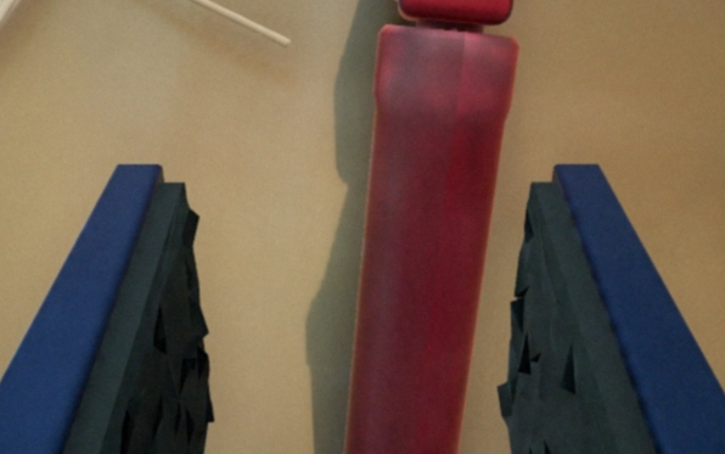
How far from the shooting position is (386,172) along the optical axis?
98mm

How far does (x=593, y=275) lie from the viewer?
6.3cm

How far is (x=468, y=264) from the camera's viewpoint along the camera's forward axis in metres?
0.10

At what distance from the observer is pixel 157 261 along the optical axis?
6.5 cm

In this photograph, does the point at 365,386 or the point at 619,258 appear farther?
the point at 365,386

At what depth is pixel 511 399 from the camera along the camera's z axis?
0.273 ft

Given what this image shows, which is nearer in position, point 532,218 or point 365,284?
point 532,218

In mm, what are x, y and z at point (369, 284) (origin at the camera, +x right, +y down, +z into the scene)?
(1, 6, 101)

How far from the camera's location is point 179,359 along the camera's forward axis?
7.2cm

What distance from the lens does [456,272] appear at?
9.8cm

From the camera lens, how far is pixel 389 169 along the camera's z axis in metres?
0.10

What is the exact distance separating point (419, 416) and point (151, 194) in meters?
0.04

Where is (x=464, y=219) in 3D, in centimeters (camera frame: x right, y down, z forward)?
(1.1, -0.1, 9.7)

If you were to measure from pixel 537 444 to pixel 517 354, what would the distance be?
10mm

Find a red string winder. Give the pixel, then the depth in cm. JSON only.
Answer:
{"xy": [408, 265], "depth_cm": 9.8}

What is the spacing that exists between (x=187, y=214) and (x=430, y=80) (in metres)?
0.03
